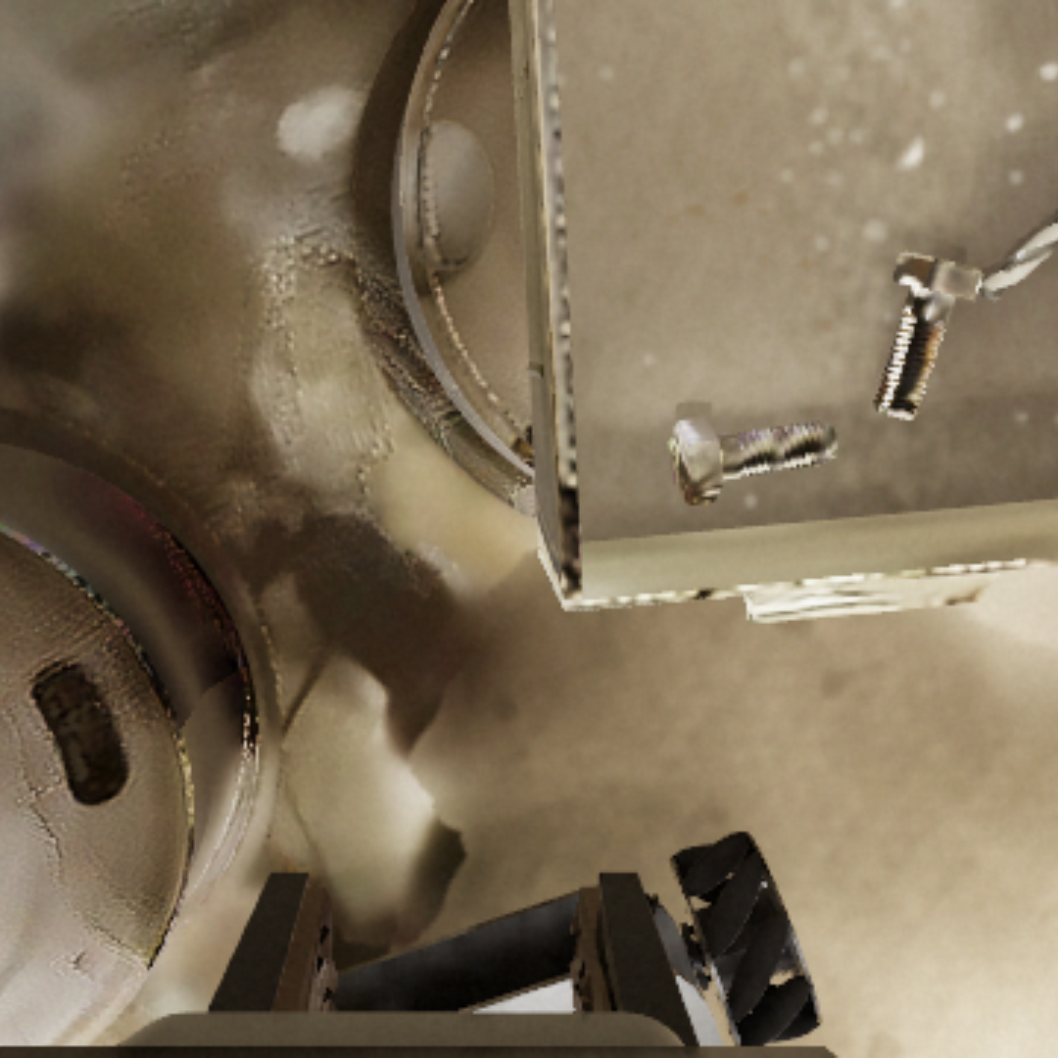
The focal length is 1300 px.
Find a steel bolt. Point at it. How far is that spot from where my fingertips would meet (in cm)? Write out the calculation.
Where the fingertips would meet: pixel (453, 988), depth ≈ 13.8 cm
Steel bolt: pixel (736, 456), depth ≈ 27.4 cm
Ahead = object depth - fingertip depth = 27.4 - 13.8 = 13.6 cm
Right of the fingertips ≈ 5.6 cm
Down from the fingertips ≈ -6.4 cm
Distance = √(ahead² + right² + down²) = √(13.6² + 5.6² + (-6.4)²) = 16.0 cm
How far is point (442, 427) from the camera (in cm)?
118.2
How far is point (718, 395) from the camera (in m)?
0.285
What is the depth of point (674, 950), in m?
1.129
